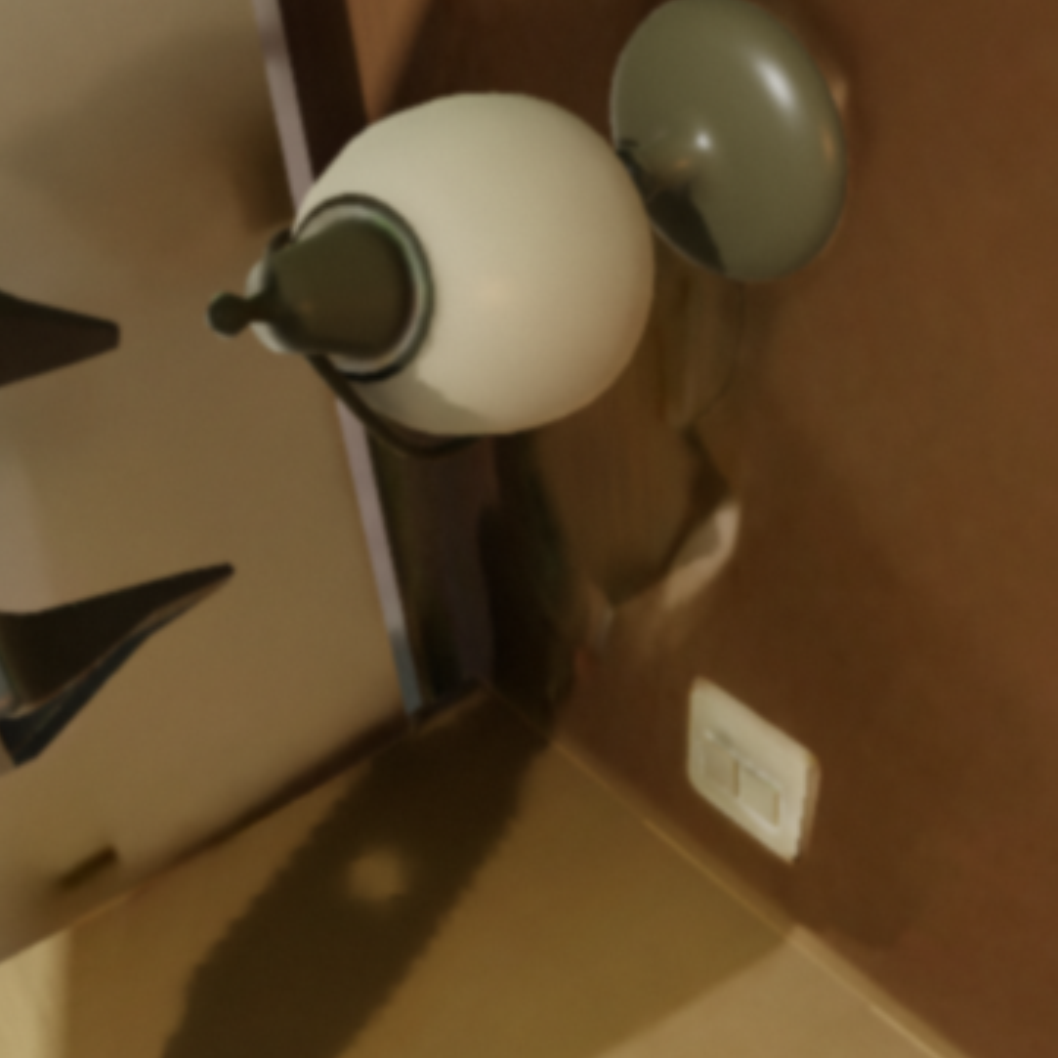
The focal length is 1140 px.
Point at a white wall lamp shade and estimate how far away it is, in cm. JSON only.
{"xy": [502, 218], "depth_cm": 30.5}
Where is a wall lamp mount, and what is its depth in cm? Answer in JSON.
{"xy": [748, 145], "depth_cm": 35.6}
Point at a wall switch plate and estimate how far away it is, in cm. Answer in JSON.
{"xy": [704, 707], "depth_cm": 55.2}
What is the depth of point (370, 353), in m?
0.312
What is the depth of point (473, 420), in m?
0.338
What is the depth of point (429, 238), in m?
0.302
